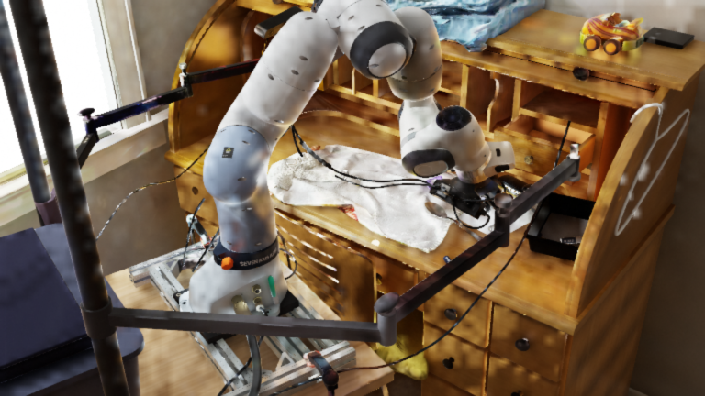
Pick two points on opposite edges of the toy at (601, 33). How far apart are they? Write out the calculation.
Real span ≈ 13.0 cm
Endpoints: (579, 33), (642, 33)
Span in pixels = 642 − 579 = 63 px
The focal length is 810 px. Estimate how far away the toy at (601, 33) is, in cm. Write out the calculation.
Depth = focal length × real span ÷ span in pixels = 810 × 13.0 ÷ 63 = 167.1 cm
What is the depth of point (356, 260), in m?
1.806
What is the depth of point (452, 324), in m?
1.869
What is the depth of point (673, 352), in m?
2.247
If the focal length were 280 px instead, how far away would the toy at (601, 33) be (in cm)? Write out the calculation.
Depth = focal length × real span ÷ span in pixels = 280 × 13.0 ÷ 63 = 57.8 cm
